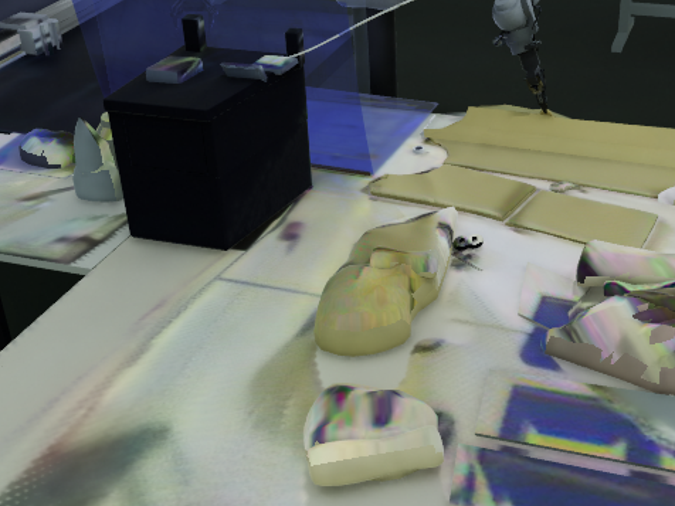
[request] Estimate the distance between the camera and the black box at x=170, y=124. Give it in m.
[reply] 2.30
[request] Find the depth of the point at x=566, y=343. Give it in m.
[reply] 1.99
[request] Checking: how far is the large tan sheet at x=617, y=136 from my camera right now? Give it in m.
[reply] 2.81
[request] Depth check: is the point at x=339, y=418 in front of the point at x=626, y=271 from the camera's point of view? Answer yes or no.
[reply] yes
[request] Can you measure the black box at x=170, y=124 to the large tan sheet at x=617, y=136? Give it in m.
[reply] 1.22
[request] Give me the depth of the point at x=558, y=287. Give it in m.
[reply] 2.21
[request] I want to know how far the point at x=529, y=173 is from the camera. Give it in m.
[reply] 2.68
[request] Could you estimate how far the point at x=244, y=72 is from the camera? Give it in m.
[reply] 2.38
